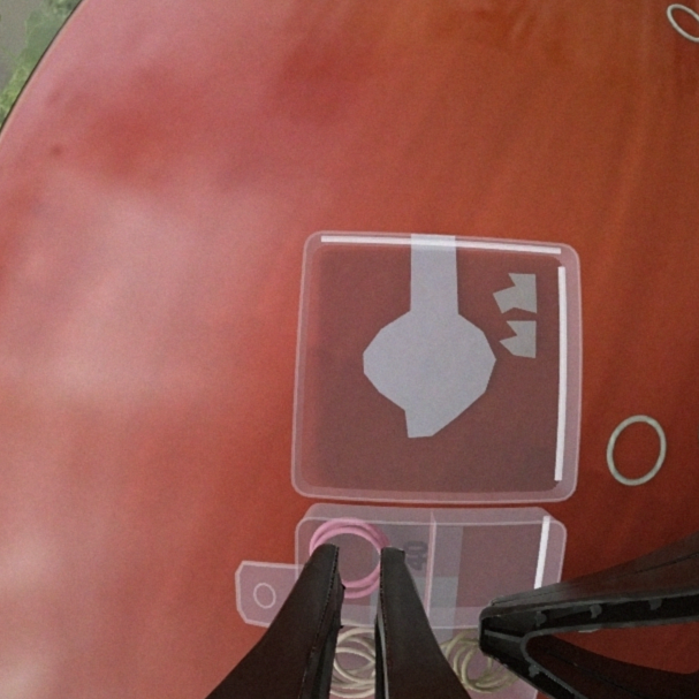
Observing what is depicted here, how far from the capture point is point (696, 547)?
0.071m

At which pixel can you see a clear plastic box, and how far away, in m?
(453,396), 0.114 m

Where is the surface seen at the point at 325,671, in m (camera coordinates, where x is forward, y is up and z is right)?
(0.077, -0.065, -0.006)

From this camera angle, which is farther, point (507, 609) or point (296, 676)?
point (507, 609)

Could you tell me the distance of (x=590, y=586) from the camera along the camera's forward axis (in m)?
0.081

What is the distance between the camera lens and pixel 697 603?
0.058 m

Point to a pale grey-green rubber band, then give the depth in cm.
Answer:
(638, 417), 11.0 cm

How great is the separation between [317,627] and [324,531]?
47 millimetres

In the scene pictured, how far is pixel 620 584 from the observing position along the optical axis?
0.244 ft

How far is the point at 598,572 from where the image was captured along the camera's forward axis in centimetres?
8.6

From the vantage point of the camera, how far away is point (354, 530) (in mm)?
110

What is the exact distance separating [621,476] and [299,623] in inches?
3.75

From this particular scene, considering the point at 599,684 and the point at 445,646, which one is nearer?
the point at 599,684

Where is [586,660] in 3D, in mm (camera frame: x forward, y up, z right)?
(83, -77, 56)

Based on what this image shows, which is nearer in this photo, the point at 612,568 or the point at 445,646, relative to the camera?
the point at 612,568

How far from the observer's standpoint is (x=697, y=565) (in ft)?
0.206

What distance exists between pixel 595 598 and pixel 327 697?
5.9 cm

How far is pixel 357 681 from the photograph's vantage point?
106mm
